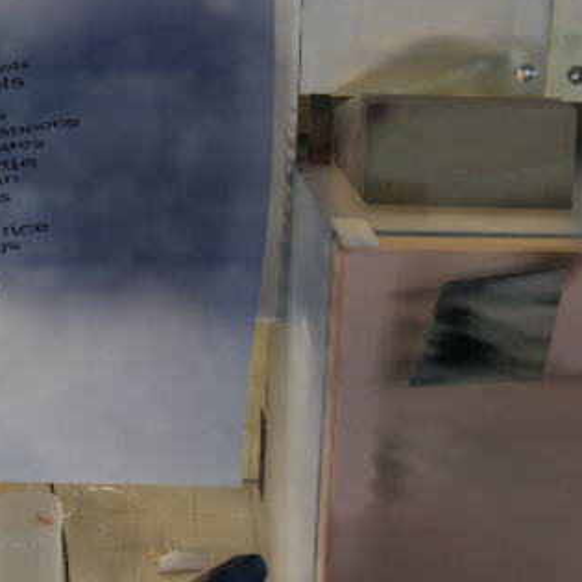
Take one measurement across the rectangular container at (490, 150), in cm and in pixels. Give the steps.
Actual span ≈ 14.7 cm
Edge pixels: (452, 206), (455, 96)
Span in pixels = √((455 − 452)² + (206 − 96)²) = 110 px
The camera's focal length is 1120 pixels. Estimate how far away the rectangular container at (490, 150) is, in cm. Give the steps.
Distance from the camera = focal length × actual span / span in pixels = 1120 × 14.7 / 110 = 149.7 cm
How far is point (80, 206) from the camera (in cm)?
180.1
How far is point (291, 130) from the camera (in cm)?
177.3
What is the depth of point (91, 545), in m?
2.018
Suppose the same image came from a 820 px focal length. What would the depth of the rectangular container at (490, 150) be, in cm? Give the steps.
Distance from the camera = focal length × actual span / span in pixels = 820 × 14.7 / 110 = 109.6 cm
